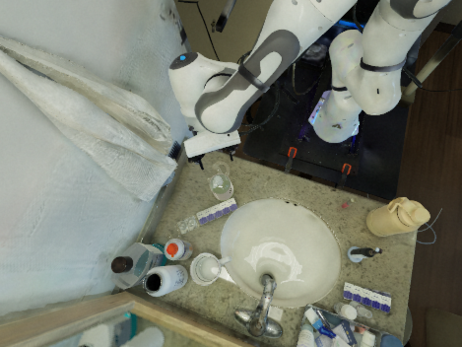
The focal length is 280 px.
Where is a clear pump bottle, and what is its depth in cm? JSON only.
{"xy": [218, 184], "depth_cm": 90.6}
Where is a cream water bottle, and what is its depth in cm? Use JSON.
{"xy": [379, 225], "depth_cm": 88.8}
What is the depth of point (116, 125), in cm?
53.2
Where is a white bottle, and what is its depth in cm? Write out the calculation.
Position in the image: (163, 276)
Edges: (160, 266), (170, 291)
Size in the image = √((170 − 160)² + (291 − 266)²) = 27 px
Physical size ≈ 7.8 cm
Depth = focal length × physical size ÷ size in the image = 280 × 7.8 ÷ 27 = 80.9 cm
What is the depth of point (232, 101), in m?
0.528
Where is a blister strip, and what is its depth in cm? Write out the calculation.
Position in the image: (213, 212)
Edges: (198, 219), (236, 203)
Size in the image = √((236 − 198)² + (219 − 203)²) = 41 px
Physical size ≈ 14.9 cm
Depth = focal length × physical size ÷ size in the image = 280 × 14.9 ÷ 41 = 101.8 cm
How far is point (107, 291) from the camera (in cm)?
84.0
